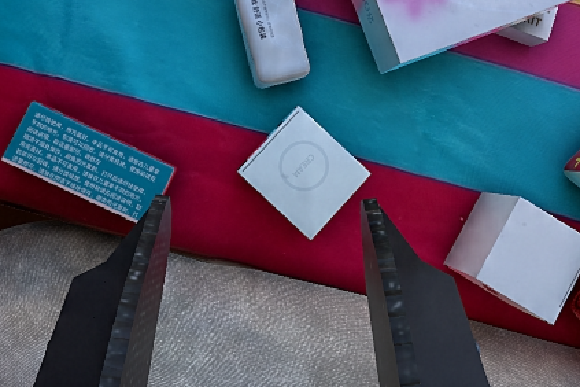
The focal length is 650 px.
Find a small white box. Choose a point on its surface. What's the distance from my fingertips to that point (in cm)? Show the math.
Where the fingertips would meet: pixel (265, 205), depth ≈ 15.8 cm
Small white box: pixel (327, 173), depth ≈ 28.2 cm
Ahead = object depth − fingertip depth = 28.2 − 15.8 = 12.4 cm
Right of the fingertips ≈ 2.5 cm
Down from the fingertips ≈ 0.5 cm
Straight-line distance = √(ahead² + right² + down²) = √(12.4² + 2.5² + 0.5²) = 12.7 cm
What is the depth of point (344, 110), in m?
0.321
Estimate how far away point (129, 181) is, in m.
0.285
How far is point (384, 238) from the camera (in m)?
0.132
